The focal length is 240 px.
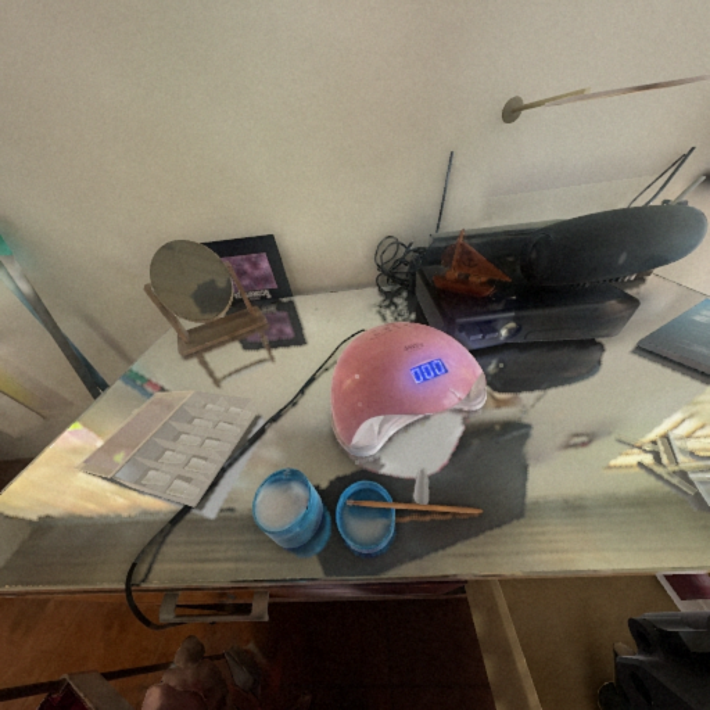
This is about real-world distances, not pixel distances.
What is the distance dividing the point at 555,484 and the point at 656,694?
22.6 centimetres

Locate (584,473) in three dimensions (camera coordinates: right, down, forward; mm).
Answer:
(245, 127, 253)

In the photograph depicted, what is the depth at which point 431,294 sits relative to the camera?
1.412 ft

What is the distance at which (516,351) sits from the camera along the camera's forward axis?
0.401 m

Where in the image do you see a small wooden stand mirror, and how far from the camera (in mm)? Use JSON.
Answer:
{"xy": [205, 280], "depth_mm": 479}

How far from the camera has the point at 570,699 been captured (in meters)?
0.258

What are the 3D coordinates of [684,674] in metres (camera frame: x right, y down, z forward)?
(0.090, 0.087, 0.065)

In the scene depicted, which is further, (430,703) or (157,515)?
(430,703)

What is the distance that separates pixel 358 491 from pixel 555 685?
1.020 ft

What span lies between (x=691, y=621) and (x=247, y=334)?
59.6 centimetres

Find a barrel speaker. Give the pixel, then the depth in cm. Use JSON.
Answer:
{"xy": [558, 258], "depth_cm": 33.1}

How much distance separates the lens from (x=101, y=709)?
0.295 m

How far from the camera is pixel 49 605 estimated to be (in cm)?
86.5

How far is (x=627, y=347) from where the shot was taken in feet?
1.246

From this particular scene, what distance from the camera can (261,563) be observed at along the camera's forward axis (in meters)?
0.227

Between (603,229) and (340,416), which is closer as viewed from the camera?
(340,416)

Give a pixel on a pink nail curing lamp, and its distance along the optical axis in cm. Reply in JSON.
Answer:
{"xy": [372, 382], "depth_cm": 26.3}

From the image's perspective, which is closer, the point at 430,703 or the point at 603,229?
the point at 603,229

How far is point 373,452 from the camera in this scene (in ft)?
0.950

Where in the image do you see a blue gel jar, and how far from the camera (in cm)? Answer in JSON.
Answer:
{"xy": [282, 511], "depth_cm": 21.3}

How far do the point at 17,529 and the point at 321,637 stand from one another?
33.89 inches
